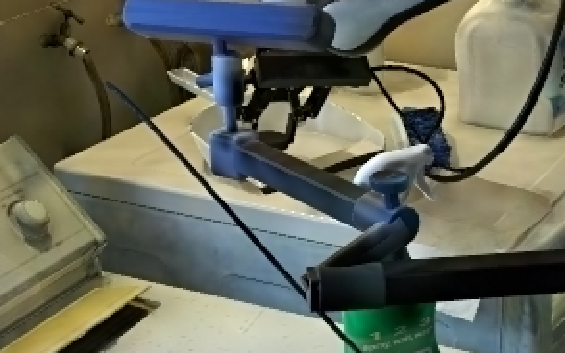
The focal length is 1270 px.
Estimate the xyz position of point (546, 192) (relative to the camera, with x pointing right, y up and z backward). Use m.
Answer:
(0.338, -0.021, -1.607)

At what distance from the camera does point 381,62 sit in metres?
2.007

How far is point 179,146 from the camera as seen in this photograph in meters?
1.804

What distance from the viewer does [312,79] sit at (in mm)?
1555

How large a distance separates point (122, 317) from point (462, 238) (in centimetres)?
40.6

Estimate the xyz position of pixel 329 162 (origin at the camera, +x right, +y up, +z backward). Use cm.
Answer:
(6.3, 1.9, -170.4)

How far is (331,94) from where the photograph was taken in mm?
2027

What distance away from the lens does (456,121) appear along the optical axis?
1891 millimetres

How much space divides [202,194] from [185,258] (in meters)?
0.098

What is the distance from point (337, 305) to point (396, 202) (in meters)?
0.082

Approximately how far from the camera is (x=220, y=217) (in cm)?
162.0

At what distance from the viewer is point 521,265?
0.848 m

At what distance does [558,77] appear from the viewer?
1786 mm

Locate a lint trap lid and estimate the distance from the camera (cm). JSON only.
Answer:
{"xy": [100, 305], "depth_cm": 147.1}

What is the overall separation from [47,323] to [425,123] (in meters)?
0.603
